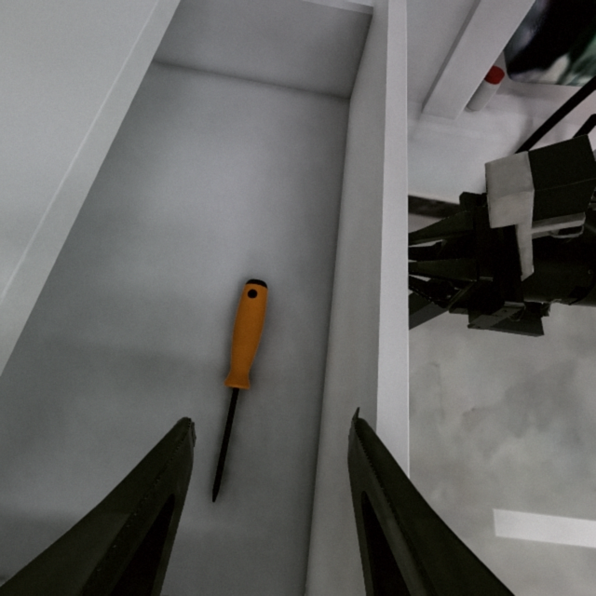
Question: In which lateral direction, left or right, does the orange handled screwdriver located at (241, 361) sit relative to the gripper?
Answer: Left

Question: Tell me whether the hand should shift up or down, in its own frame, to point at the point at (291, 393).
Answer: Down

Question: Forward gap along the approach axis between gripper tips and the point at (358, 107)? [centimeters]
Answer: Approximately 29.7 centimeters

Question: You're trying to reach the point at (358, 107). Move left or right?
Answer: Right

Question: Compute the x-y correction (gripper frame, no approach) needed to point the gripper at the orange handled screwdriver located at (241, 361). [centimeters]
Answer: Left by 3.7 centimeters / down by 7.7 centimeters

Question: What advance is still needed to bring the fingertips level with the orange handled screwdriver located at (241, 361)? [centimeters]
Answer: Approximately 12.1 centimeters

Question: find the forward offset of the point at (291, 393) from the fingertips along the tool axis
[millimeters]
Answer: Approximately 119 millimeters

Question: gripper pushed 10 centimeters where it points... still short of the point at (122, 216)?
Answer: Yes

